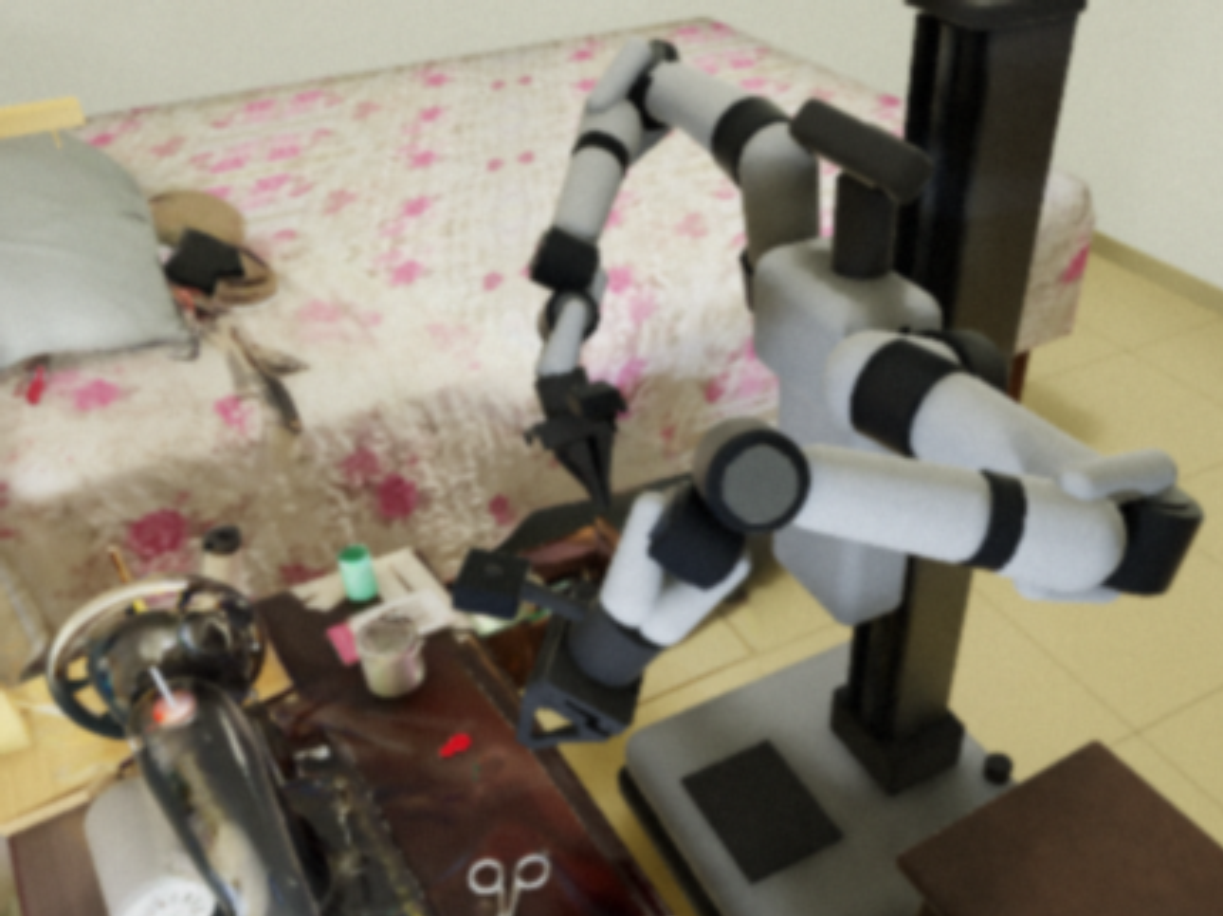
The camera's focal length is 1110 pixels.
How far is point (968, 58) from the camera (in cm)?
97.1
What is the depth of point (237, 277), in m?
1.64
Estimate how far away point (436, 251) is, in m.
1.78
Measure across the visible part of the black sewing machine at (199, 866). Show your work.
True size: about 20.4 cm
Edges: (108, 915), (361, 782)
Size in pixels = sqrt((361 - 108)^2 + (915 - 782)^2) = 286 px
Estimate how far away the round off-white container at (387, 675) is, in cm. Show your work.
True size: about 4.8 cm
Edges: (367, 681), (423, 666)
Size in pixels = sqrt((423 - 367)^2 + (681 - 666)^2) = 58 px
Depth = focal length * true size / size in pixels = 1110 * 4.8 / 58 = 91.9 cm
